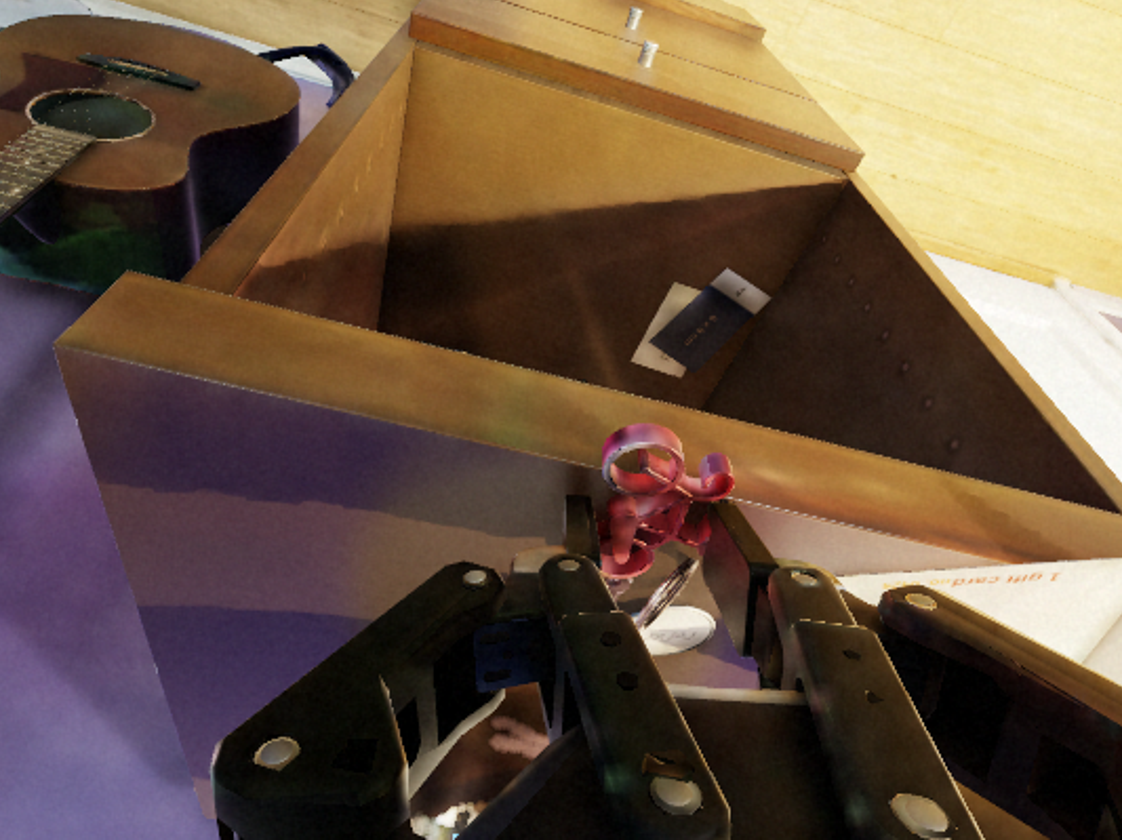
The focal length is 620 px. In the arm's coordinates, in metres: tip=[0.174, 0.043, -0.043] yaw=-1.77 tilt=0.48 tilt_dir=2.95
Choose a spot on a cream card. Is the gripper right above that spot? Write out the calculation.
Cream card: at (683, 293)
Going straight down, the gripper lands at: (646, 522)
Error right in the image: about 0.085 m
Error up in the image: about -0.162 m (measured in the arm's xy plane; from this camera angle, the point appears above the landing spot)
Image right, in the arm's axes = (cos(yaw), sin(yaw)) = (cos(-1.77), sin(-1.77)) = (-0.198, -0.980)
Image up, in the arm's axes = (-sin(yaw), cos(yaw)) = (0.980, -0.198)
Move = error right * image right + error up * image up = 0.085 * (-0.198, -0.980) + (-0.162) * (0.980, -0.198) = (-0.176, -0.051) m
Goal = tip + move = (0.174, 0.043) + (-0.176, -0.051) = (-0.002, -0.008) m
Distance to move = sqrt((-0.176)^2 + (-0.051)^2) = 0.183 m
Lined up (within 0.02 m)? 0.183 >= 0.02, so no
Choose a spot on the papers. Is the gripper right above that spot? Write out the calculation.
Papers: at (687, 340)
Going straight down, the gripper lands at: (646, 522)
Error right in the image: about 0.095 m
Error up in the image: about -0.210 m (measured in the arm's xy plane; from this camera angle, the point appears above the landing spot)
Image right, in the arm's axes = (cos(yaw), sin(yaw)) = (cos(-1.77), sin(-1.77)) = (-0.198, -0.980)
Image up, in the arm's axes = (-sin(yaw), cos(yaw)) = (0.980, -0.198)
Move = error right * image right + error up * image up = 0.095 * (-0.198, -0.980) + (-0.210) * (0.980, -0.198) = (-0.225, -0.052) m
Goal = tip + move = (0.174, 0.043) + (-0.225, -0.052) = (-0.051, -0.009) m
Distance to move = sqrt((-0.225)^2 + (-0.052)^2) = 0.231 m
Lined up (within 0.02 m)? 0.231 >= 0.02, so no
